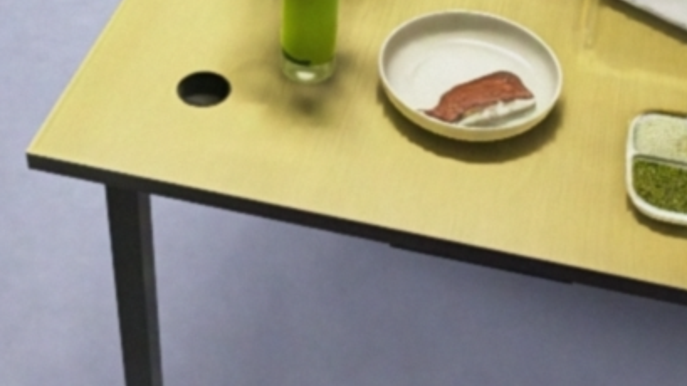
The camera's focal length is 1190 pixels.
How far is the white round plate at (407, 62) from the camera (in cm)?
135.8
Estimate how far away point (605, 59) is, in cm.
144.2
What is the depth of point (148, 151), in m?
1.266
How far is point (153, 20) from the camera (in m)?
1.432
